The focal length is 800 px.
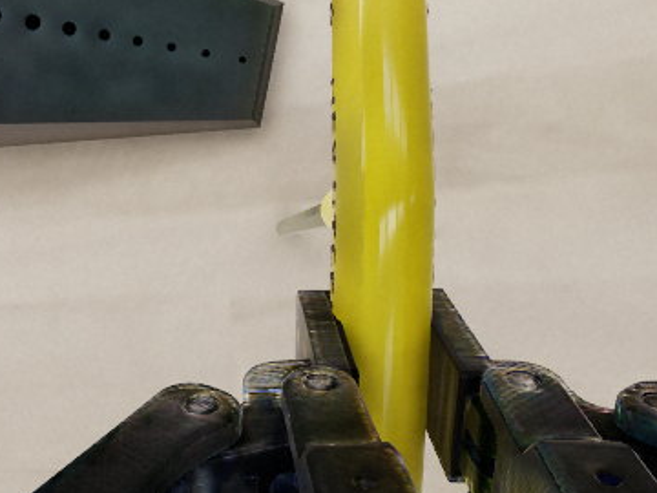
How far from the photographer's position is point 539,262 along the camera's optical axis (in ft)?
1.107

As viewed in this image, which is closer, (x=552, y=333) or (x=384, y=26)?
(x=384, y=26)

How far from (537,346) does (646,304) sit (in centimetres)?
4.3

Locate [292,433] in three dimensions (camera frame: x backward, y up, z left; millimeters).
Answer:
(-113, -26, 5)

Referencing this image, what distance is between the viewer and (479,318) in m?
0.345

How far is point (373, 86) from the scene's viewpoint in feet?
0.482

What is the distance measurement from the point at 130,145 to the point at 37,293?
0.303 feet

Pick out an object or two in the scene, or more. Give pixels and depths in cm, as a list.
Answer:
- black stand (75, 55): 34.2 cm
- large yellow wrench (375, 154): 14.5 cm

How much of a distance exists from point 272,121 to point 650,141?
149 mm

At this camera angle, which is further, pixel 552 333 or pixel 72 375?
pixel 72 375

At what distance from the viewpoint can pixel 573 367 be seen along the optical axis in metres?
0.340

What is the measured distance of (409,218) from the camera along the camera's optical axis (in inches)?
5.74

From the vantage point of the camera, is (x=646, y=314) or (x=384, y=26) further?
(x=646, y=314)

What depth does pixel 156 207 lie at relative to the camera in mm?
371

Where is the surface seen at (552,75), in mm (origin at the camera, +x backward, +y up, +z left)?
(-328, 67, -86)

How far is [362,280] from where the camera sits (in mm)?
147

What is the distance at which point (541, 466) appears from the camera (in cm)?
10.5

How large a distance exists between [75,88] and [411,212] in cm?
24.4
